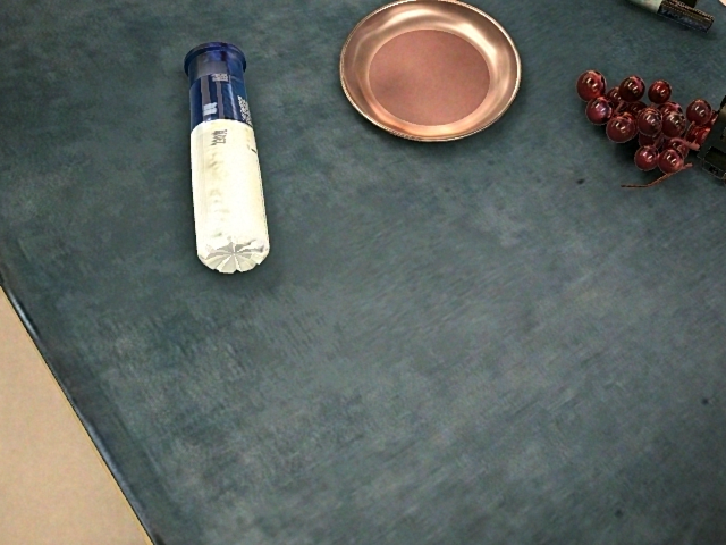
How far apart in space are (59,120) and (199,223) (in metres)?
0.17

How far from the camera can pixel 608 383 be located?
724 mm

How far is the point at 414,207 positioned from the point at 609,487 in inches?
9.44

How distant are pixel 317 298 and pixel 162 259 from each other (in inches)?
4.45

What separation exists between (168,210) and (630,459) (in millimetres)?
363

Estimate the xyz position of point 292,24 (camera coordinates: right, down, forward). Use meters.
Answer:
(-0.057, -0.198, 0.867)

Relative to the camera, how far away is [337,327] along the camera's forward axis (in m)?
0.74

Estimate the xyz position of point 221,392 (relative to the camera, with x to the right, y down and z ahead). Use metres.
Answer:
(-0.093, 0.079, 0.718)

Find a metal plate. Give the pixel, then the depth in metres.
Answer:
(454, 85), 0.837 metres

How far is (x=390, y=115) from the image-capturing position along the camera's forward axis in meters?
0.82

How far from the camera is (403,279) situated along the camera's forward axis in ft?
2.49

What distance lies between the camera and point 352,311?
0.75 m

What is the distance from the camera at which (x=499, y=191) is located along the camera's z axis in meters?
0.80

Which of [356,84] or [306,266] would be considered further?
[356,84]

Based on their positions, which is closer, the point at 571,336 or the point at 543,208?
the point at 571,336

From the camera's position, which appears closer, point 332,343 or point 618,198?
point 332,343

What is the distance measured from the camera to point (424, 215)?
784 millimetres

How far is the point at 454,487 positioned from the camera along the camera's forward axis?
27.12 inches
